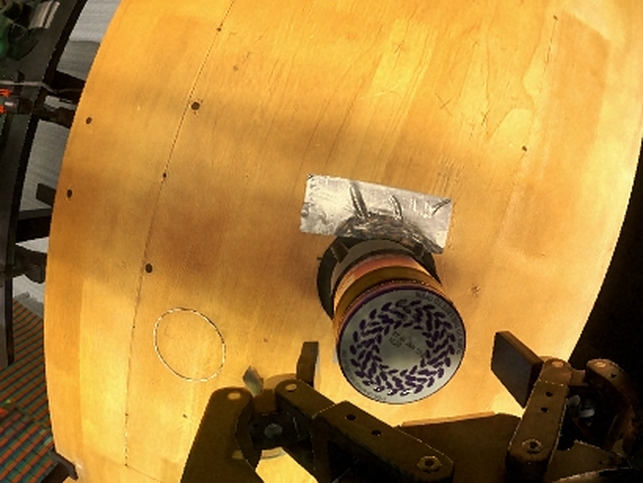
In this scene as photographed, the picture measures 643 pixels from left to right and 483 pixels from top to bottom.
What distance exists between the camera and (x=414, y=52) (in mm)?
266

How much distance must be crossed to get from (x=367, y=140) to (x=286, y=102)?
0.077m

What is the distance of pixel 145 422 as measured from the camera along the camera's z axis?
33.6 cm

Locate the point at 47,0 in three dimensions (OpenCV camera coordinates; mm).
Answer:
(-387, -341, 293)

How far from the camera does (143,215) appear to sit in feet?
0.990

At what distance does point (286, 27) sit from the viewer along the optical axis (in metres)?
0.270

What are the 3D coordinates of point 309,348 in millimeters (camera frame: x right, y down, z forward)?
(-5, 46, 142)

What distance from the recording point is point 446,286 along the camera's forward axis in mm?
291

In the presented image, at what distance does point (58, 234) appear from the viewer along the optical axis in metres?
0.312

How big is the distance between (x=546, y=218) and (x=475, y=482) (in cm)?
28.7

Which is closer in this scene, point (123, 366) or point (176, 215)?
point (176, 215)

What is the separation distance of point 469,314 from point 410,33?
10.30 inches

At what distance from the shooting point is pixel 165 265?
0.307 meters

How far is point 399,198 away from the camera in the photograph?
28.4 centimetres

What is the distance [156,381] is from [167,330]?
69 millimetres

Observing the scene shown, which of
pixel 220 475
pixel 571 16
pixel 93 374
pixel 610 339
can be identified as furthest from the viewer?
pixel 610 339

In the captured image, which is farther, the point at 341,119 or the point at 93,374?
the point at 93,374
